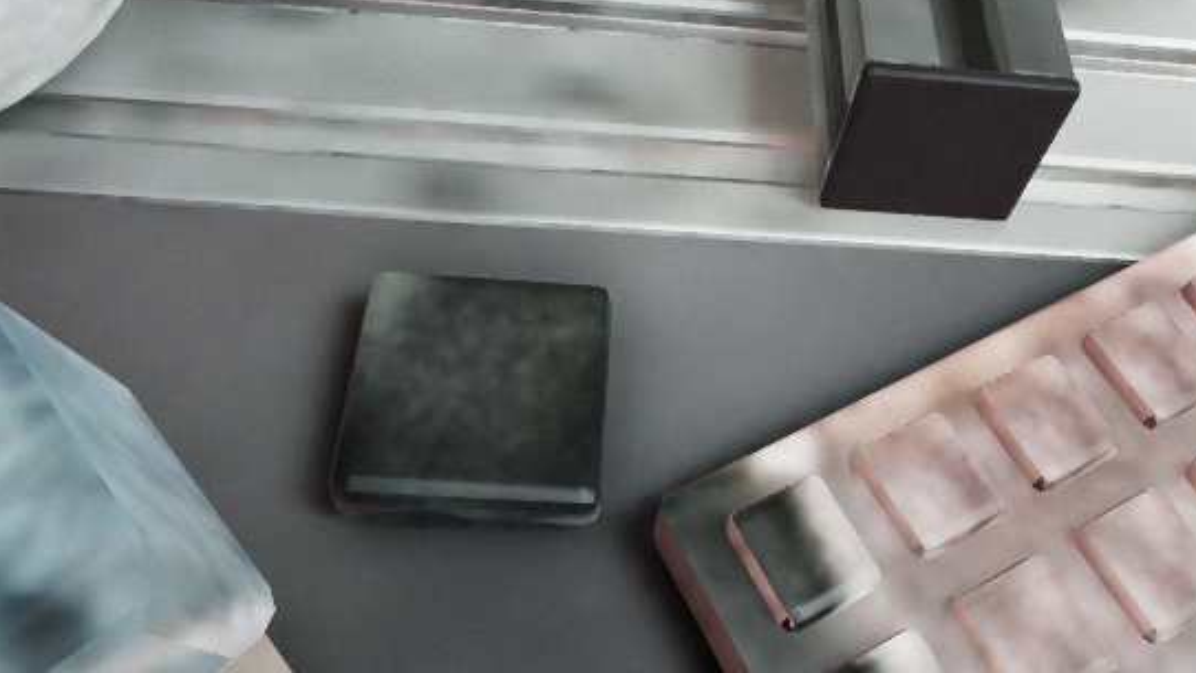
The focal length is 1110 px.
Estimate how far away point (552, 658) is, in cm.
13.0
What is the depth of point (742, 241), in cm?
16.7
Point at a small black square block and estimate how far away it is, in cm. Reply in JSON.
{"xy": [497, 418], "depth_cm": 13.6}
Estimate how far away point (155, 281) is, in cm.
15.2
